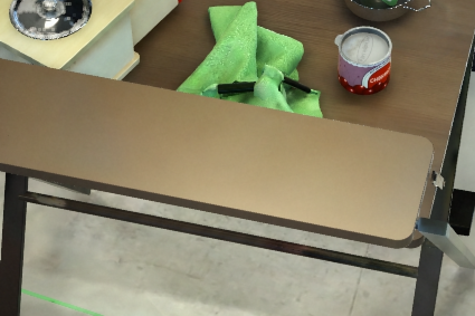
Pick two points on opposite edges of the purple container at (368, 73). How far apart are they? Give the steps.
True span ≈ 6.4 cm
Endpoints: (337, 72), (390, 74)
Apparent span = √((390 - 337)² + (74 - 72)²) = 53 px
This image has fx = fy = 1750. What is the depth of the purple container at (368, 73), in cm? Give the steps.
Depth = focal length × true span / apparent span = 1750 × 6.4 / 53 = 211.3 cm
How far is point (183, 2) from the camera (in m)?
2.26
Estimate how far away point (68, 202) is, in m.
2.47
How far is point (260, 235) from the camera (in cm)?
290.0
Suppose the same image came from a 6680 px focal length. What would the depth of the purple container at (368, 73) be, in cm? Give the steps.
Depth = focal length × true span / apparent span = 6680 × 6.4 / 53 = 806.6 cm
